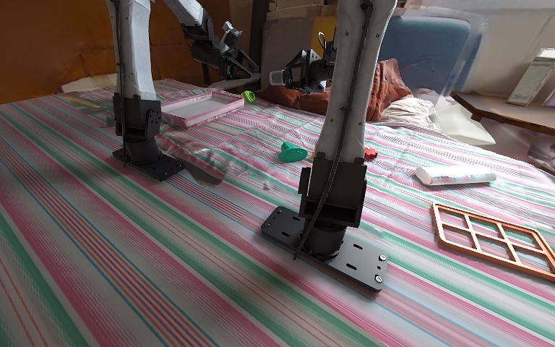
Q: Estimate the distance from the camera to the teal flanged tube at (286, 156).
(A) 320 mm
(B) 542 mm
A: (B) 542 mm
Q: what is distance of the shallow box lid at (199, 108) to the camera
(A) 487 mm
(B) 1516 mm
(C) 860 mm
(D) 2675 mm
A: (C) 860 mm
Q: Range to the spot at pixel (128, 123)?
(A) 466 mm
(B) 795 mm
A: (A) 466 mm
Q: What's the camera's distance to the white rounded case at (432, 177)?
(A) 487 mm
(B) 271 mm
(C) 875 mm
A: (A) 487 mm
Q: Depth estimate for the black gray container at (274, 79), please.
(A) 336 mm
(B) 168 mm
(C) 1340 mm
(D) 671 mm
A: (D) 671 mm
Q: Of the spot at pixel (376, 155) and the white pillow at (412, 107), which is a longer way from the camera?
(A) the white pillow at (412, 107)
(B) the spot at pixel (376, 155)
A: (A) the white pillow at (412, 107)
